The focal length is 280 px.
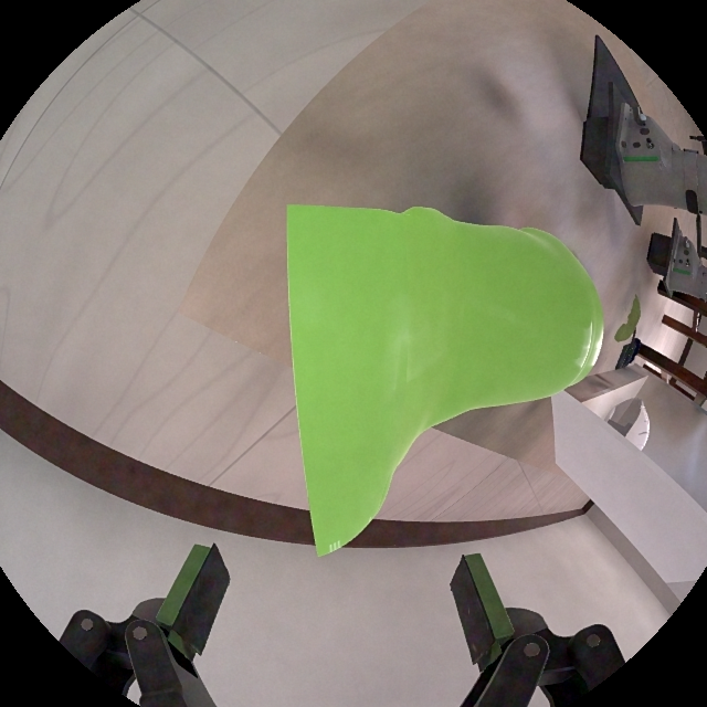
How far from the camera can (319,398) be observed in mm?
174

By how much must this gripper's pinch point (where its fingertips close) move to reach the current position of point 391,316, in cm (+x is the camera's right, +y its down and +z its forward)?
(3.2, -10.2, 10.3)

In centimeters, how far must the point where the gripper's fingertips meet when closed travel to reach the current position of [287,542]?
45.6

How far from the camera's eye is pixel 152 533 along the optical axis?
28.9cm

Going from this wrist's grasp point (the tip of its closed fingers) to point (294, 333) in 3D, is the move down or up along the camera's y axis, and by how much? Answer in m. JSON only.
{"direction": "up", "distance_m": 0.088}

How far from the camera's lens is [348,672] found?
0.765 ft

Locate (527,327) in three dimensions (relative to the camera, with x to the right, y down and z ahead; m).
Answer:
(0.173, -0.026, 0.245)

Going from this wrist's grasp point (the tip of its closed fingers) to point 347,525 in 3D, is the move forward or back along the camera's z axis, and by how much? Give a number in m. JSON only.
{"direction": "forward", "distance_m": 0.121}

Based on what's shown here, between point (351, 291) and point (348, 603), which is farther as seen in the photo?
point (348, 603)

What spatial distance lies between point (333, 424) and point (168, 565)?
365 millimetres

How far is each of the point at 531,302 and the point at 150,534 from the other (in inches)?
22.77

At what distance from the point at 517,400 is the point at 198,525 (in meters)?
0.513

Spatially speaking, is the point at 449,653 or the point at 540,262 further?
the point at 449,653

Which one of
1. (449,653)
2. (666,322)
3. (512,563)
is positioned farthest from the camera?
(666,322)

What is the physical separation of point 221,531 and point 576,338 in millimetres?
589

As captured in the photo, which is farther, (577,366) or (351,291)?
(577,366)

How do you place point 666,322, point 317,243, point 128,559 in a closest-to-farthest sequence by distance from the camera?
1. point 317,243
2. point 128,559
3. point 666,322

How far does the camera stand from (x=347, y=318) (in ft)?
0.573

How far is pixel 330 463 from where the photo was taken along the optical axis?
187 millimetres

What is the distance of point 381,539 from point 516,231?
0.655m

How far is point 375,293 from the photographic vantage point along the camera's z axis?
18.3cm

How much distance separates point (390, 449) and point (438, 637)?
0.529 m

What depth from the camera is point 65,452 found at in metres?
0.262

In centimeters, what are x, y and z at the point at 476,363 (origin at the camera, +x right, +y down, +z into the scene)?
(11.8, 1.0, 25.4)

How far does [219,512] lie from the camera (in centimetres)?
39.7

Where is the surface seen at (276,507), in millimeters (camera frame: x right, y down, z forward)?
(-150, 302, 487)

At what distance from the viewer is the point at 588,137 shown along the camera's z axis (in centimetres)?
30.9
